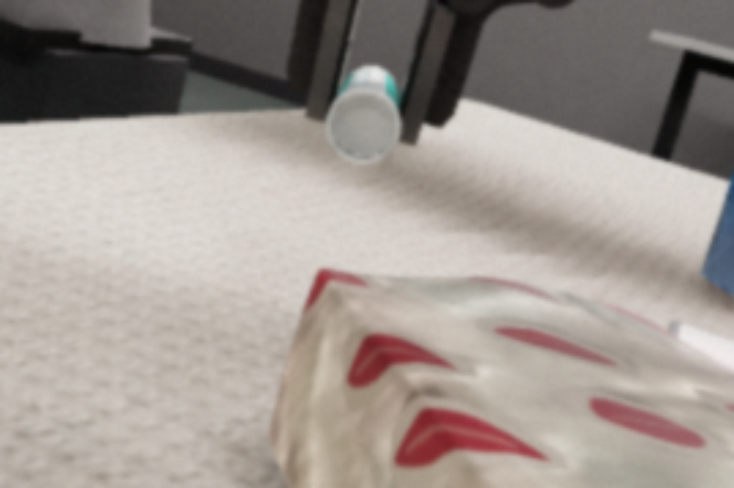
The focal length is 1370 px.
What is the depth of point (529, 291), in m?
0.250
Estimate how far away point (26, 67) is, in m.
0.726
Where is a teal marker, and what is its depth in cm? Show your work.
Pixel: (349, 122)
Edges: (329, 115), (399, 115)
Apparent size = 399 − 329 = 70 px
Real size ≈ 1.6 cm
Depth = focal length × real size / apparent size = 1370 × 1.6 / 70 = 31.3 cm
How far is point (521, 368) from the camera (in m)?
0.213
